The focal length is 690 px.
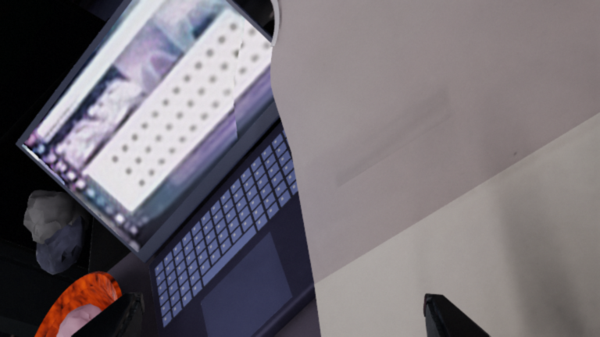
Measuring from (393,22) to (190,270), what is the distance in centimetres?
43.4

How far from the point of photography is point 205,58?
0.791 metres

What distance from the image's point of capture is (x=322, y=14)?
551 mm

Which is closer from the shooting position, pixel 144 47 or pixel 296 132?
pixel 296 132

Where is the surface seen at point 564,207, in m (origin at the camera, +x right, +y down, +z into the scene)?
(0.124, 0.018, 0.322)

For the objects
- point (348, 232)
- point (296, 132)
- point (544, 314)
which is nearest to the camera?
point (544, 314)

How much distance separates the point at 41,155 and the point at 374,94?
1.822 feet

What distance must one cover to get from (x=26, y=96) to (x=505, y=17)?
0.935 meters

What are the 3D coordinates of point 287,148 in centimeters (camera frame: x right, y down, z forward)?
(-1.4, -2.2, 76.0)

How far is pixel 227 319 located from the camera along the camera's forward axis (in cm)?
71.0

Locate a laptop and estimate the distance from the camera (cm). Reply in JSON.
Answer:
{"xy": [167, 86], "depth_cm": 80.9}

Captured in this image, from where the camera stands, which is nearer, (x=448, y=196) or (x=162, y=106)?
(x=448, y=196)

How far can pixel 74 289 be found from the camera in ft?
2.940

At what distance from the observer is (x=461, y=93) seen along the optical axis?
40.3 centimetres

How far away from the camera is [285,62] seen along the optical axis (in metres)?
0.561

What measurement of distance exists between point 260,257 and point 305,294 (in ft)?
0.284

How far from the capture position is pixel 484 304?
33.2 cm

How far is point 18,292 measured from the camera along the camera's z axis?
1614 mm
